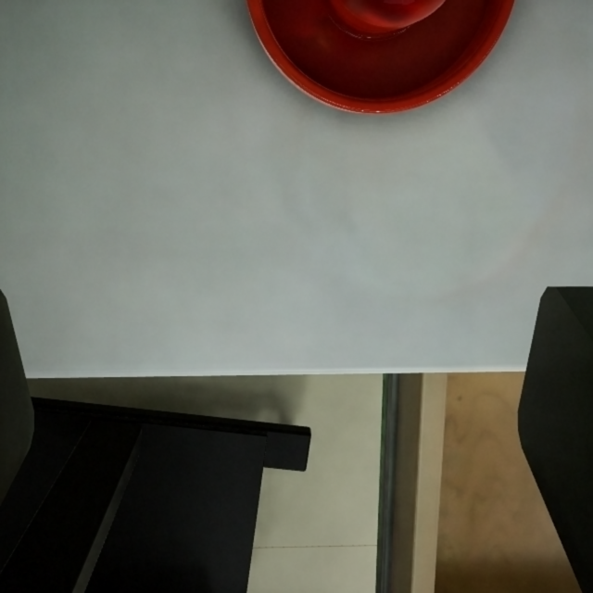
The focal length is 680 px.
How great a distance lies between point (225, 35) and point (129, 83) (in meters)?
0.033

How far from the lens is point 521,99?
0.210 meters

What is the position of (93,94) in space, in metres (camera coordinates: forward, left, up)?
(0.208, 0.062, 0.062)

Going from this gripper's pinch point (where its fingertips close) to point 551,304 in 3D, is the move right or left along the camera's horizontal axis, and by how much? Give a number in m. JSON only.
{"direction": "right", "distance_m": 0.029}

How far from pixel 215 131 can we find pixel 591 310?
0.165m

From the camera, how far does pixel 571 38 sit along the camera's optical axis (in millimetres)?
205

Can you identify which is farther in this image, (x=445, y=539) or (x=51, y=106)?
(x=445, y=539)

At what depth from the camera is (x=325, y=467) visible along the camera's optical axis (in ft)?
3.912

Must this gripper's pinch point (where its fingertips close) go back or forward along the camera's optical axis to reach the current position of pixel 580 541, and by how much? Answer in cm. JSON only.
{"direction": "back", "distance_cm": 1.7}

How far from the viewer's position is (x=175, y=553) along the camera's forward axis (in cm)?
111.3

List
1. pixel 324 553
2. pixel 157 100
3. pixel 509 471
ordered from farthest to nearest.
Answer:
pixel 324 553, pixel 509 471, pixel 157 100

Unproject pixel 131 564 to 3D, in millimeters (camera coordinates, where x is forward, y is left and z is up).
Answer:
(1117, 273, -443)

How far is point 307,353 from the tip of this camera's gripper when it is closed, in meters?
0.152

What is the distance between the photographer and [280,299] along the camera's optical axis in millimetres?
227

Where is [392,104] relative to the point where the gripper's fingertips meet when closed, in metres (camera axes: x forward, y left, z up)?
(0.108, -0.029, 0.059)

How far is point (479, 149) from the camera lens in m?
0.214

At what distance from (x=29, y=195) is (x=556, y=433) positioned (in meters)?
0.190

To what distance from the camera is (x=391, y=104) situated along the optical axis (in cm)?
18.9

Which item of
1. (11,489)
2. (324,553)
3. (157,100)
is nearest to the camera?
(157,100)

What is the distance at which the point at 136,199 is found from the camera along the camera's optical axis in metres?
0.217

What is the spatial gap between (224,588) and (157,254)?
104.5 centimetres

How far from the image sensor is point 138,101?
209 mm

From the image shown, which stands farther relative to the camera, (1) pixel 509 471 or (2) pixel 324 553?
(2) pixel 324 553

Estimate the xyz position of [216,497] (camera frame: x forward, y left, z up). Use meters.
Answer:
(1.087, 0.129, -0.322)

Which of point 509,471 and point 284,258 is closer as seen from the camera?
point 284,258

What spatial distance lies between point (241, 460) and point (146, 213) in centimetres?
90.0

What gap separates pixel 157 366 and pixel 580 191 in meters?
0.152
